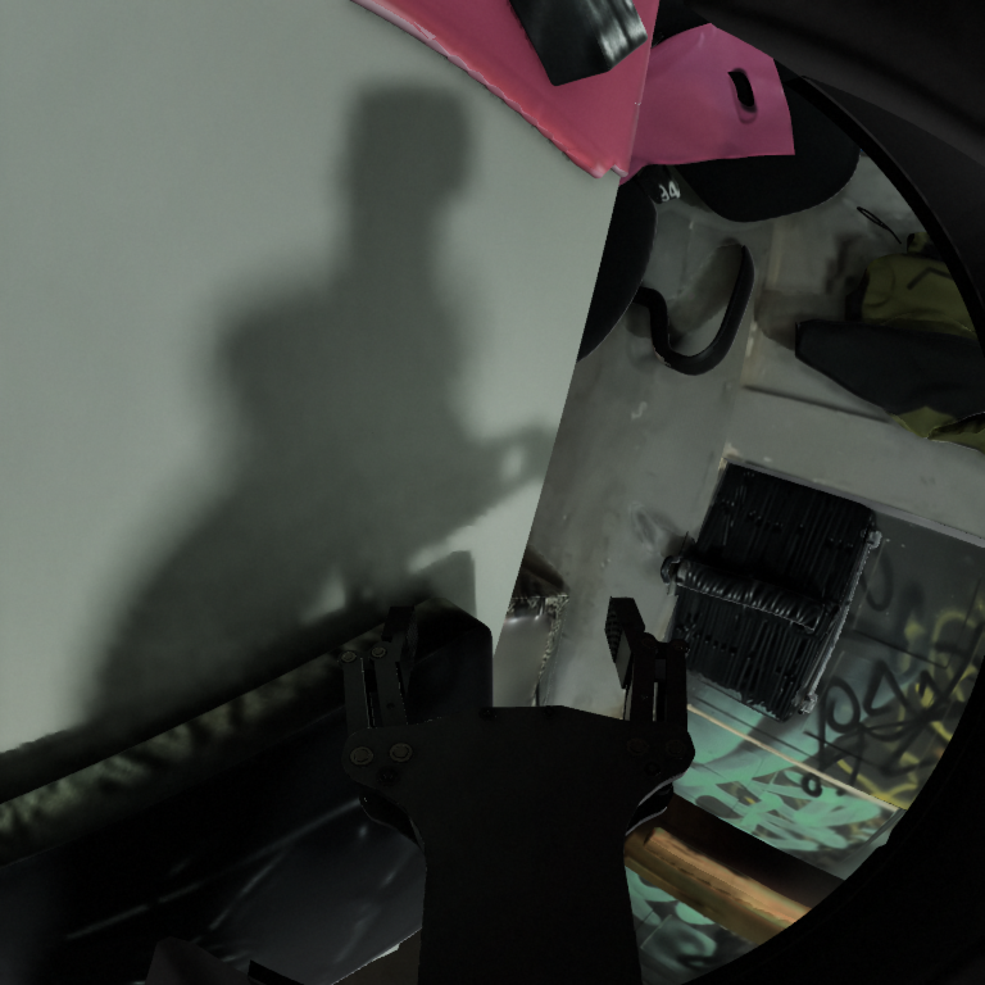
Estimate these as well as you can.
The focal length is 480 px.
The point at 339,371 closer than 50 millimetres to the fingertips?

nope

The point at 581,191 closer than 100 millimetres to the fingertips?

nope

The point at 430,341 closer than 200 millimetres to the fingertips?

yep

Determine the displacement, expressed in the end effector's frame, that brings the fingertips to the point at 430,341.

left 31 millimetres, up 91 millimetres, forward 46 millimetres

